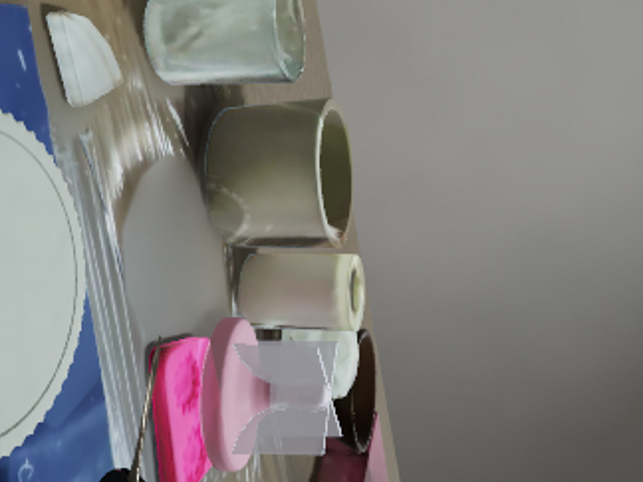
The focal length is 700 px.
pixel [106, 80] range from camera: 12 inches
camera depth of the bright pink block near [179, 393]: 14 inches
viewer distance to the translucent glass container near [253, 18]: 13 inches
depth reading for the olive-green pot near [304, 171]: 16 inches
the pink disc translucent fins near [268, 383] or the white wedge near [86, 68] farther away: the pink disc translucent fins
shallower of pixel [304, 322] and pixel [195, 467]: pixel [195, 467]
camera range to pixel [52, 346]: 7 inches
